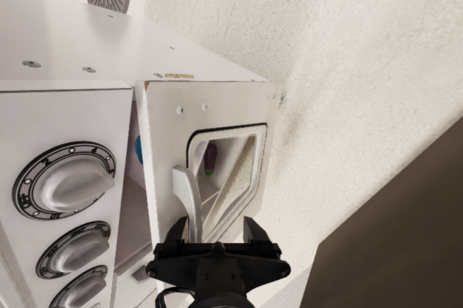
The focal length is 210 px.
What side-to-side motion aligns the claw with the spot at pixel [108, 38]? Measure in cm. Just the number. Positive means right. Answer: -11.1
Teleop check — nudging the hand 9 centimetres forward, would it still be short of the spot at pixel [108, 38]? Answer: no
